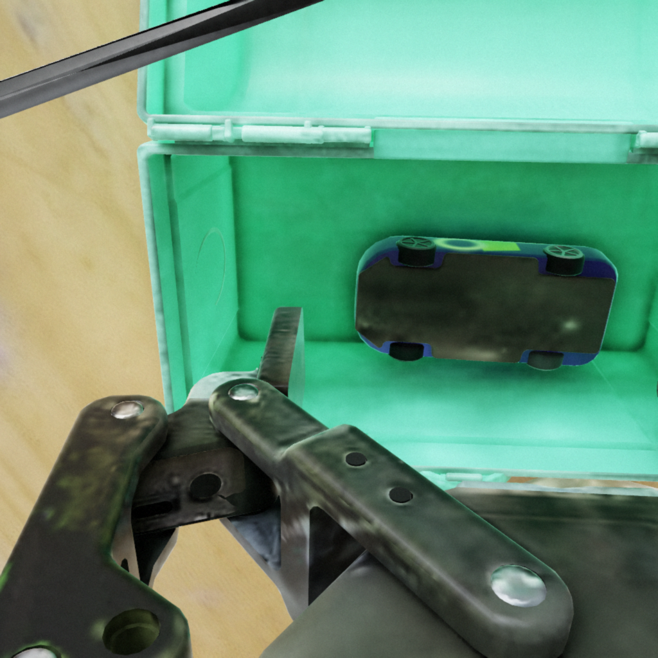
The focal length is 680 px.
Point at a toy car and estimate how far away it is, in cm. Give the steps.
Position in the image: (402, 310)
Opposite edges: (355, 296), (610, 311)
Size in pixels = sqrt((610 - 355)^2 + (311 - 296)^2) = 255 px
Actual size ≈ 6.7 cm
Depth = focal length * actual size / size in pixels = 680 * 6.7 / 255 = 17.9 cm
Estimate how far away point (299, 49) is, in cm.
16.5
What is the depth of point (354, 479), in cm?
8.8
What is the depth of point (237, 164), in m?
0.19
